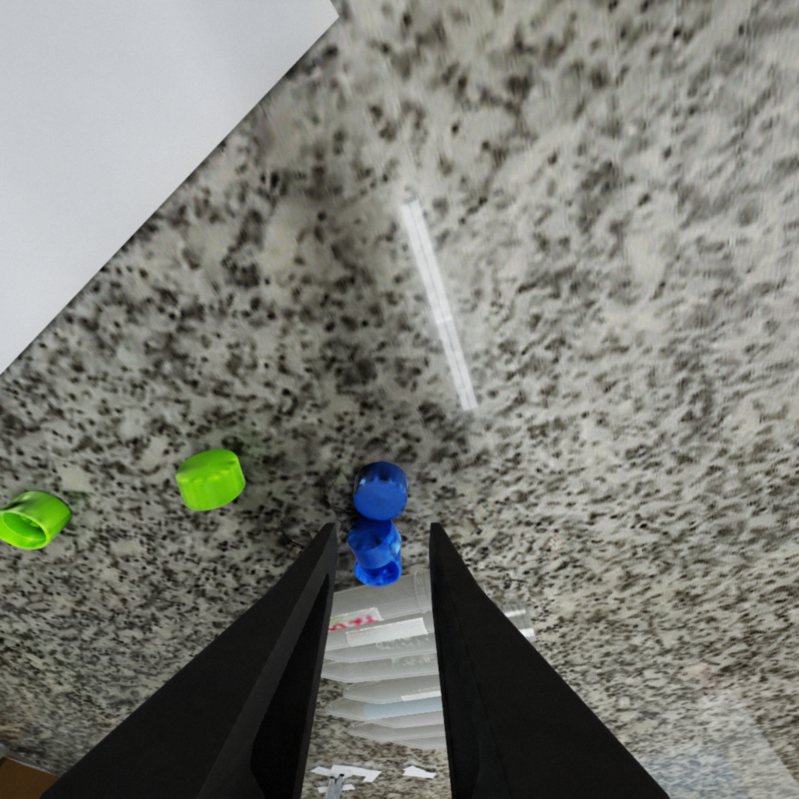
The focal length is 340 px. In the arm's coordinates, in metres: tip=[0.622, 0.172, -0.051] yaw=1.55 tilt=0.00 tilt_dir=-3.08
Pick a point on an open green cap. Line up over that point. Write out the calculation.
Open green cap: pixel (36, 509)
Going straight down, the gripper lands at: (385, 498)
Error right in the image ≈ -0.141 m
Error up in the image ≈ -0.008 m
Image right, in the arm's axes = (cos(yaw), sin(yaw)) = (cos(1.55), sin(1.55)) = (0.021, 1.000)
Image up, in the arm's axes = (-sin(yaw), cos(yaw)) = (-1.000, 0.021)
Move = error right × image right + error up × image up = -0.141 × (0.021, 1.000) + (-0.008) × (-1.000, 0.021) = (0.005, -0.141) m
Goal = tip + move = (0.622, 0.172) + (0.005, -0.141) = (0.627, 0.031) m
Length of the move = √(0.005² + (-0.141)²) = 0.141 m
Already lined up (within 0.02 m)? 0.141 ≥ 0.02, so no
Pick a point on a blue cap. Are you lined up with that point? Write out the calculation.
Blue cap: pixel (387, 479)
Going straight down, the gripper lands at: (385, 498)
Error right in the image ≈ 0.001 m
Error up in the image ≈ 0.009 m
Image right, in the arm's axes = (cos(yaw), sin(yaw)) = (cos(1.55), sin(1.55)) = (0.021, 1.000)
Image up, in the arm's axes = (-sin(yaw), cos(yaw)) = (-1.000, 0.021)
Move = error right × image right + error up × image up = 0.001 × (0.021, 1.000) + 0.009 × (-1.000, 0.021) = (-0.009, 0.001) m
Goal = tip + move = (0.622, 0.172) + (-0.009, 0.001) = (0.613, 0.173) m
Length of the move = √((-0.009)² + 0.001²) = 0.009 m
Lined up (within 0.02 m)? 0.009 < 0.02, so yes
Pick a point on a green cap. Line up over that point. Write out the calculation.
Green cap: pixel (205, 471)
Going straight down, the gripper lands at: (385, 498)
Error right in the image ≈ -0.063 m
Error up in the image ≈ 0.017 m
Image right, in the arm's axes = (cos(yaw), sin(yaw)) = (cos(1.55), sin(1.55)) = (0.021, 1.000)
Image up, in the arm's axes = (-sin(yaw), cos(yaw)) = (-1.000, 0.021)
Move = error right × image right + error up × image up = -0.063 × (0.021, 1.000) + 0.017 × (-1.000, 0.021) = (-0.018, -0.063) m
Goal = tip + move = (0.622, 0.172) + (-0.018, -0.063) = (0.604, 0.109) m
Length of the move = √((-0.018)² + (-0.063)²) = 0.066 m
Already lined up (within 0.02 m)? 0.066 ≥ 0.02, so no
